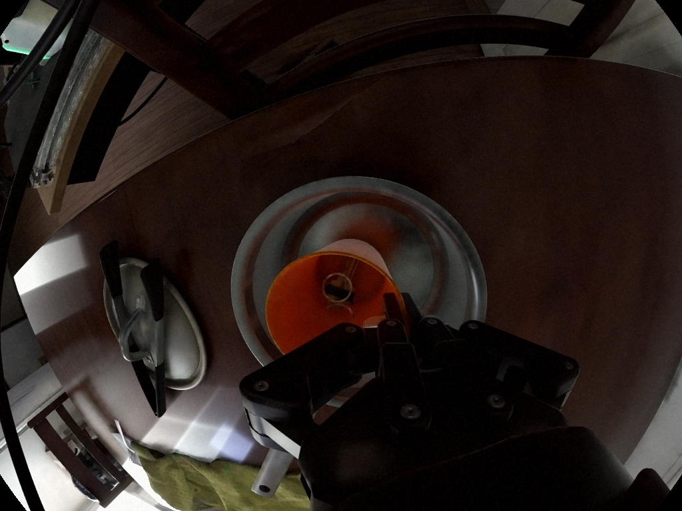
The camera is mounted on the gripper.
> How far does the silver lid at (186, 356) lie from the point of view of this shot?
I'd estimate 28.9 cm.
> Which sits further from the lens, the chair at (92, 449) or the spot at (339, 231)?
My answer is the chair at (92, 449).
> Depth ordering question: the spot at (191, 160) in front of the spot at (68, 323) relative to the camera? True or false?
true
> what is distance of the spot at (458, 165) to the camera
Roughly 19.7 cm.
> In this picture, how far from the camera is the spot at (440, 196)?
20.6 cm, roughly.
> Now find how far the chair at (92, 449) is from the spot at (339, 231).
Straight line: 121.9 cm.
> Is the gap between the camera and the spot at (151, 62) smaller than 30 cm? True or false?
true
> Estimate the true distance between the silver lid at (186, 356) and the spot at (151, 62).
30.8 cm
